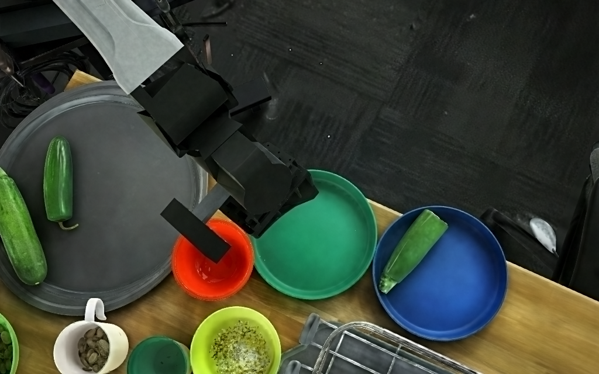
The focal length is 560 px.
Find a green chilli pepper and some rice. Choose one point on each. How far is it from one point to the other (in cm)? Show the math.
Green chilli pepper: pixel (63, 209), depth ≈ 81.1 cm
Rice: pixel (248, 342), depth ≈ 77.8 cm
Offset in the image plane ≈ 32.5 cm
Depth offset = 81.1 − 77.8 = 3.3 cm
Distance = √(offset in the image plane² + depth offset²) = √(32.5² + 3.3²) = 32.7 cm
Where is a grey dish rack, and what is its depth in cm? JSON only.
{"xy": [312, 328], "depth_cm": 66.9}
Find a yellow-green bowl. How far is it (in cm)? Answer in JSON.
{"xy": [215, 322], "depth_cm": 77.4}
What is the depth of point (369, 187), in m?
1.610
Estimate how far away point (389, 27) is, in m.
1.729
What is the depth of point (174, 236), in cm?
82.2
